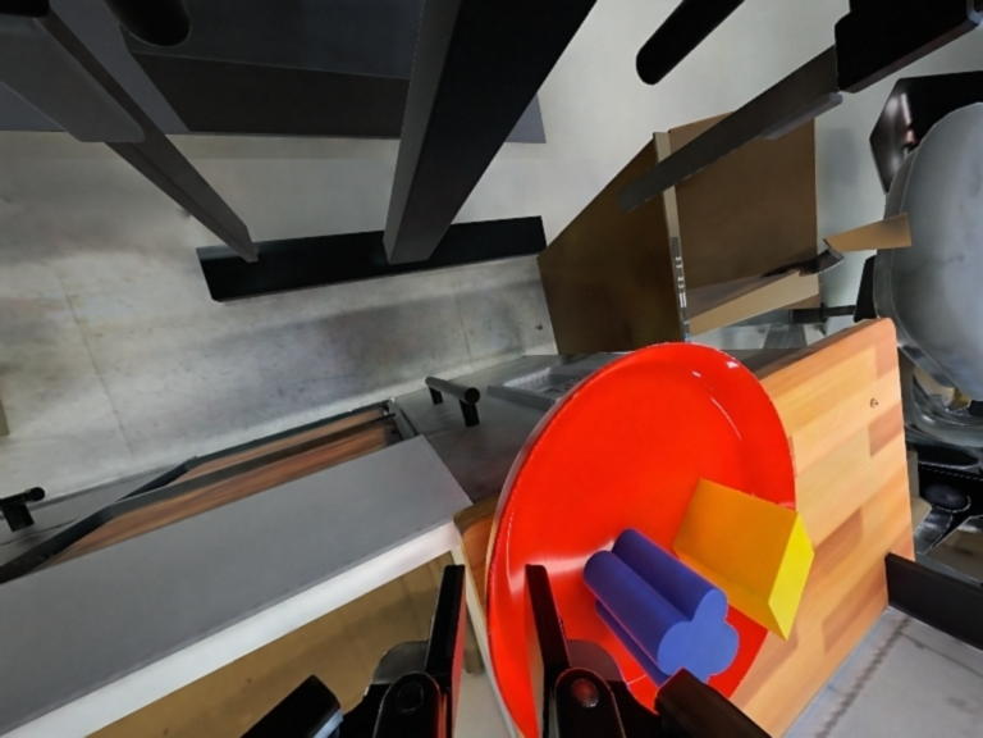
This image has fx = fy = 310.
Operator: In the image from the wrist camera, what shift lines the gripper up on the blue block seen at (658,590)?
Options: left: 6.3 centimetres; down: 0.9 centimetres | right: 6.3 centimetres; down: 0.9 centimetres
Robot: right: 6.3 centimetres; down: 0.9 centimetres
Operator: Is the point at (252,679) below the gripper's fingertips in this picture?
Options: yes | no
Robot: yes
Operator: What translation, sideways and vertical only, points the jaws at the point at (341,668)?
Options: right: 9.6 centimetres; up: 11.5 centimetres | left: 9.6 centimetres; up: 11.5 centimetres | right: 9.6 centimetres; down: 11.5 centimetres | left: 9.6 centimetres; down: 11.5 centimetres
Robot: left: 9.6 centimetres; down: 11.5 centimetres
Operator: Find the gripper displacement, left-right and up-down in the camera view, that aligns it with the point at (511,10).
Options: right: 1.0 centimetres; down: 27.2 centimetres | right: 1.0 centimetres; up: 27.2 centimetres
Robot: right: 1.0 centimetres; up: 27.2 centimetres
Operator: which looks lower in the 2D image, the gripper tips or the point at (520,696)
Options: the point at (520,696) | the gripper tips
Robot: the point at (520,696)
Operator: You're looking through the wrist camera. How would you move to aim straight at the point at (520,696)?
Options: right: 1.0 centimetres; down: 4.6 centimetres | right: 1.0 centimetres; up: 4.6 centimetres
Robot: right: 1.0 centimetres; down: 4.6 centimetres
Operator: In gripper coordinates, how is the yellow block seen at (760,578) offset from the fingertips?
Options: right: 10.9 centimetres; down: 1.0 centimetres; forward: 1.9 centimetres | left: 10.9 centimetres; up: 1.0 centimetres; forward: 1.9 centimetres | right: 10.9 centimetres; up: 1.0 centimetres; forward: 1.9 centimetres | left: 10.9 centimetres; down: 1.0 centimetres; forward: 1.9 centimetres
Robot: right: 10.9 centimetres; down: 1.0 centimetres; forward: 1.9 centimetres
